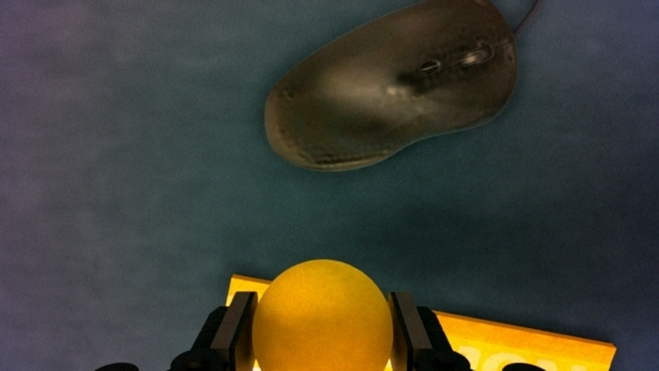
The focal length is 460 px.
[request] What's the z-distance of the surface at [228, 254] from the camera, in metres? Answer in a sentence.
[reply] The z-distance from the camera to the surface at [228, 254] is 0.239 m.
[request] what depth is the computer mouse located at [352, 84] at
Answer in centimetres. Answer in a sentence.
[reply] From the lens, the computer mouse located at [352, 84] is about 18.7 cm away.
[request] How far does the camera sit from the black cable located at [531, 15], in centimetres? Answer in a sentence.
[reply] Measured from the camera, the black cable located at [531, 15] is 20.9 cm away.
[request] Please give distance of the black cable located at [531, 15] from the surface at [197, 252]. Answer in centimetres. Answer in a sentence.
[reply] The estimated distance from the surface at [197, 252] to the black cable located at [531, 15] is 19.7 cm.
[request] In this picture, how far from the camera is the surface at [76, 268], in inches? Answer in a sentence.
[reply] From the viewpoint of this photo, the surface at [76, 268] is 9.5 in away.
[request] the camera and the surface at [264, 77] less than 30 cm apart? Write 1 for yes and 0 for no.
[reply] 1
